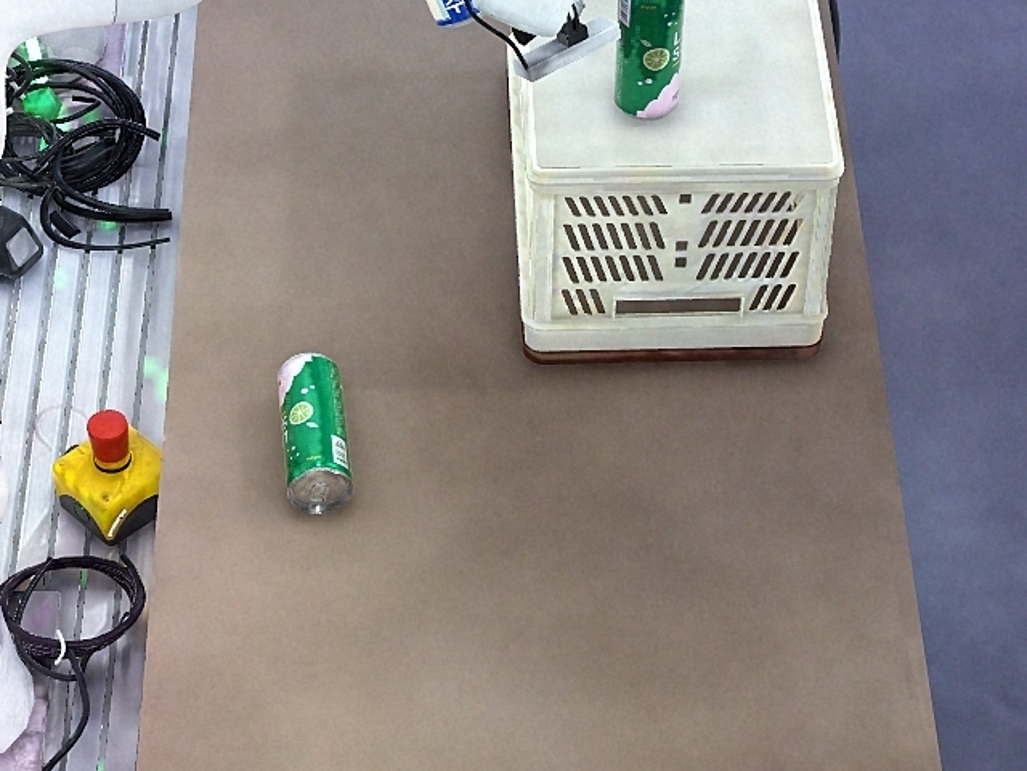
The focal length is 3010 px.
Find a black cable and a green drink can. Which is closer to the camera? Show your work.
Black cable: at (82, 199), depth ≈ 278.0 cm
Green drink can: at (318, 444), depth ≈ 237.6 cm
Compare the depths: 237.6 < 278.0
Closer: green drink can
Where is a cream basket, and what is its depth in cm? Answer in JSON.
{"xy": [769, 76], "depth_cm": 244.7}
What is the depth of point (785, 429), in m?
2.465
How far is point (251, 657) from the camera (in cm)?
229.4
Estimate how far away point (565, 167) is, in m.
2.368
